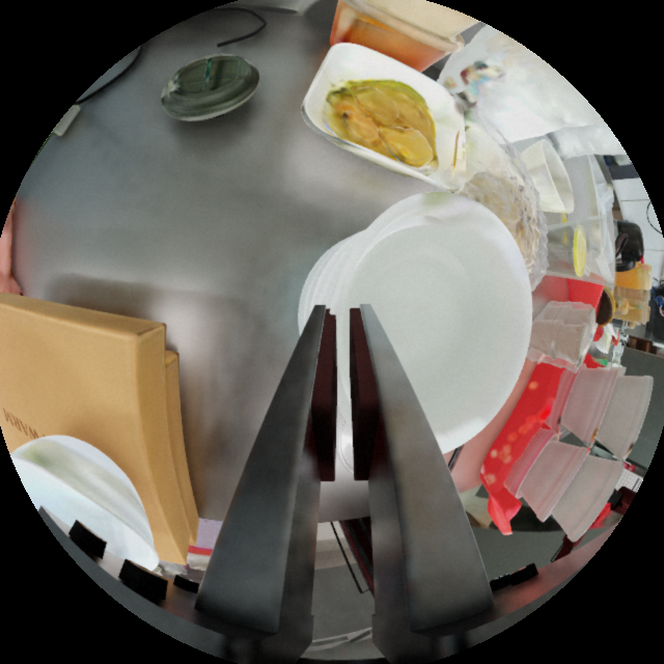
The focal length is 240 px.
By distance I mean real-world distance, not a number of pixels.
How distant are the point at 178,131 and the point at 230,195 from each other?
0.094 meters

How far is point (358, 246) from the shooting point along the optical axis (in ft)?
0.207

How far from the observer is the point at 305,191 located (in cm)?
16.7

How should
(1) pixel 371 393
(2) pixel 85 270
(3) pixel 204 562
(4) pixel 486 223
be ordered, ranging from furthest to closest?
1. (3) pixel 204 562
2. (2) pixel 85 270
3. (4) pixel 486 223
4. (1) pixel 371 393

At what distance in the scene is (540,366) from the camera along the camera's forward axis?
11.74 inches

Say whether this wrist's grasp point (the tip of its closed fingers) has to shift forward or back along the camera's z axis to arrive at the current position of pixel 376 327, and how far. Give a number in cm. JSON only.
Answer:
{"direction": "back", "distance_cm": 2.0}

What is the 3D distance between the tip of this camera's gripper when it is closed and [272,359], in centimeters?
12.2

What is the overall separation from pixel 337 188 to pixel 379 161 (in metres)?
0.042

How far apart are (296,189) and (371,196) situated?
0.217 ft

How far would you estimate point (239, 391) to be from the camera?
0.180 m

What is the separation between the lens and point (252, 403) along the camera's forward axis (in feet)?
0.607

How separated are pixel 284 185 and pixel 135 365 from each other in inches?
6.43

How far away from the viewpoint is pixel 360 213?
18.3 centimetres

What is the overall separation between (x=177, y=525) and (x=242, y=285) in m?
0.205

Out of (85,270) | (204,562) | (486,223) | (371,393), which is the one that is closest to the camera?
(371,393)

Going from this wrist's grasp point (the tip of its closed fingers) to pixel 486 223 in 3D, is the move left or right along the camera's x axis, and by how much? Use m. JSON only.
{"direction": "right", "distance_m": 0.062}

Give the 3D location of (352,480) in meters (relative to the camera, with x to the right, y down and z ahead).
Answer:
(0.023, 0.167, 0.230)

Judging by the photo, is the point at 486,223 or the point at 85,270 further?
the point at 85,270

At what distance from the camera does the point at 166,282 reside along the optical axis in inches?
5.89

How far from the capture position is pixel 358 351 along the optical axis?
0.153 feet

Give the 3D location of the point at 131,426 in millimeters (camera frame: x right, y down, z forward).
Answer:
(-105, 49, 86)

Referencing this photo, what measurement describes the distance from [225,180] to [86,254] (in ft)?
0.469

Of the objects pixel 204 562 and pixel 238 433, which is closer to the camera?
pixel 238 433

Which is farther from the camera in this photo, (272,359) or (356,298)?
(272,359)

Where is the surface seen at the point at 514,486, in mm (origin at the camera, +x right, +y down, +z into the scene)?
(303, 256, 253)

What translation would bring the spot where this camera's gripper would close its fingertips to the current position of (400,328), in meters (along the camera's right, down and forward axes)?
(0.030, -0.005, 0.036)

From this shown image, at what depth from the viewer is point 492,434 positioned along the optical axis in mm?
300
